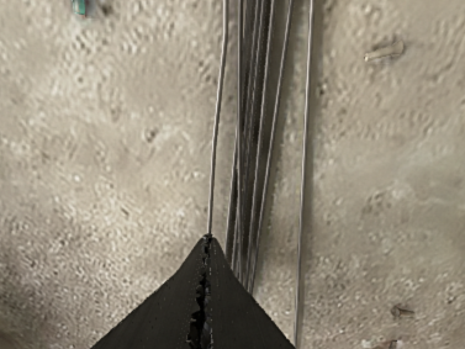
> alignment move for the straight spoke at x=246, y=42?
Right by 0.6 inches, up by 3.2 inches
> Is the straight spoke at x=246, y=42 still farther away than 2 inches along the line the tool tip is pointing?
No
